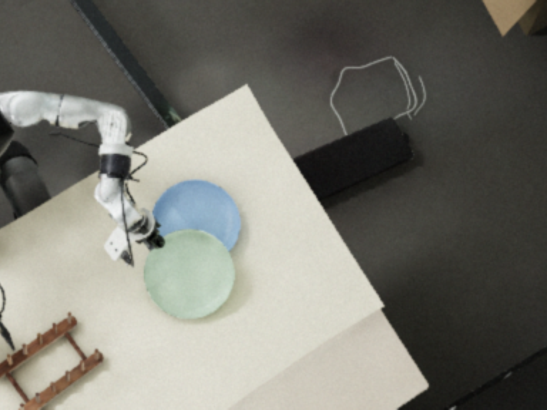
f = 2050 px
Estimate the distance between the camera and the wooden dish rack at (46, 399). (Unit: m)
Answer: Estimated at 4.25 metres.
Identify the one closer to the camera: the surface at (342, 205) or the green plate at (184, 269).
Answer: It looks like the green plate at (184, 269) is nearer.
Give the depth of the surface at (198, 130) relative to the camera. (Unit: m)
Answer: About 4.45 metres from the camera.
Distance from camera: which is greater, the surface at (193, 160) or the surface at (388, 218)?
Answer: The surface at (388, 218) is further away.
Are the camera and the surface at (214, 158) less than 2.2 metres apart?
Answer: no
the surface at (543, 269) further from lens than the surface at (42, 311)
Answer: yes
